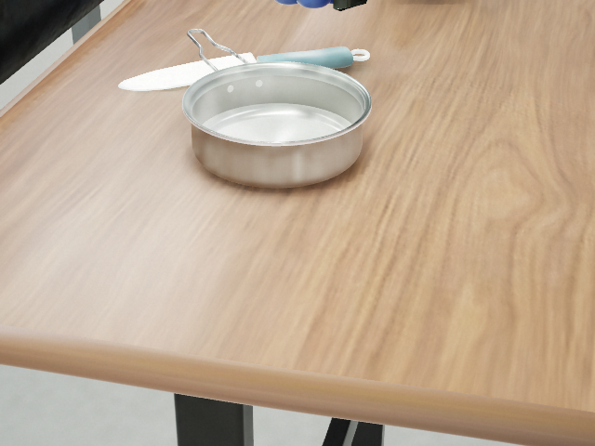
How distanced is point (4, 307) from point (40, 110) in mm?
187

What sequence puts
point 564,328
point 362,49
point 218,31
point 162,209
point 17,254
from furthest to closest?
point 218,31
point 362,49
point 162,209
point 17,254
point 564,328

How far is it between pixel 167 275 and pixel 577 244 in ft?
0.603

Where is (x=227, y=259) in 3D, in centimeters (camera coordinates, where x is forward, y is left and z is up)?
(48.1, 3.1, -1.6)

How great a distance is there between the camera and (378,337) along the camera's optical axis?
1.423ft

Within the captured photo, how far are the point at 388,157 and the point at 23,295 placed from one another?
20.3cm

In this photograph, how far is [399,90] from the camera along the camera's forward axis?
0.633 metres

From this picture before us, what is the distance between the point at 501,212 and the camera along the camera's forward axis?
51.7 centimetres

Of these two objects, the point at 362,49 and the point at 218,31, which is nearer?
the point at 362,49

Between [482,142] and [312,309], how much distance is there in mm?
176

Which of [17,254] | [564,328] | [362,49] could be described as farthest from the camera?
[362,49]

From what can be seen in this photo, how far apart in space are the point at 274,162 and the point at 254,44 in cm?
19.0

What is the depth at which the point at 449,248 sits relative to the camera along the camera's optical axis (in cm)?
48.9

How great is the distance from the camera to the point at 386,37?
701mm

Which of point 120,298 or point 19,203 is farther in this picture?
point 19,203

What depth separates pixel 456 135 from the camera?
0.585 m

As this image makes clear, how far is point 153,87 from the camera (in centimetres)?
62.9

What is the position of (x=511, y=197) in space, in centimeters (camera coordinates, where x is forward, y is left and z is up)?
(52.9, -10.4, 1.2)

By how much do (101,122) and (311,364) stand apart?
23.6 centimetres

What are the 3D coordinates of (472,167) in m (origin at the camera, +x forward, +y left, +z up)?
(0.554, -0.089, 0.028)

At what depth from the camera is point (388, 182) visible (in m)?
0.540

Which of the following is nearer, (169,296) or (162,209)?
(169,296)

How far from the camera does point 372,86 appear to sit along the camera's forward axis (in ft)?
2.089
